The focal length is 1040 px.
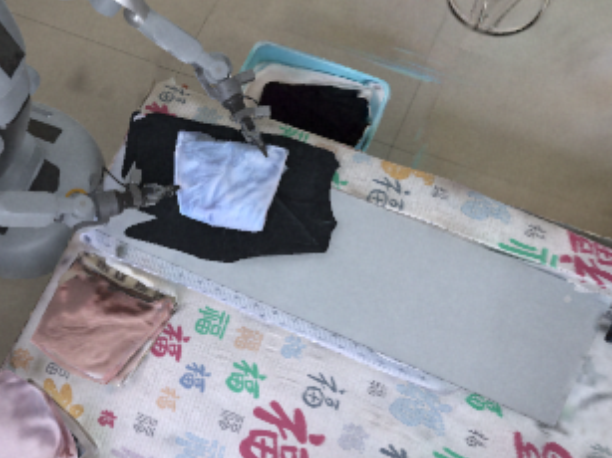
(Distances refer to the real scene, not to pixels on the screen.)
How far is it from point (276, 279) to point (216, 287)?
0.165 metres

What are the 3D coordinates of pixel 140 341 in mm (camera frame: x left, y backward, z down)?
(432, -2700, 294)

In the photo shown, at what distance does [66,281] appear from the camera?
9.227ft

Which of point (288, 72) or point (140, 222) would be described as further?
point (288, 72)

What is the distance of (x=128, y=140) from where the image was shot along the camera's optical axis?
119.19 inches

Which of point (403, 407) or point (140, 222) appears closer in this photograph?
point (403, 407)

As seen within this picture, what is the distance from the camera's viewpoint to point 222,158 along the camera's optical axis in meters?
2.971

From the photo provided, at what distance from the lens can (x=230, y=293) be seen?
2832mm

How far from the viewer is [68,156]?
3209 mm

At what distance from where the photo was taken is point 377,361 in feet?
9.048

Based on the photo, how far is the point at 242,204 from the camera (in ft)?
9.429

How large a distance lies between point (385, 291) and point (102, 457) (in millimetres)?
868

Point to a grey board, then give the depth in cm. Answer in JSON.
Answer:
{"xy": [425, 327], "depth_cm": 279.7}

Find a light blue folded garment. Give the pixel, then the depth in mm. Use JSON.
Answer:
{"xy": [234, 188], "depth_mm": 2898}

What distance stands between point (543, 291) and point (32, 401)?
1.380 meters

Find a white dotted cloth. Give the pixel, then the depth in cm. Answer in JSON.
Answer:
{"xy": [335, 345], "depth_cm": 277.2}

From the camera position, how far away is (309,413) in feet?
8.848

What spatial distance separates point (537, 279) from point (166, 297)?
1006 mm

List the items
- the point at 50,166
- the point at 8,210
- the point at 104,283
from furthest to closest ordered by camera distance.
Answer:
the point at 50,166 → the point at 104,283 → the point at 8,210

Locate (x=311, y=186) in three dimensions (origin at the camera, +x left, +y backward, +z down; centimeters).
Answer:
(-1.7, -296.6, -12.2)
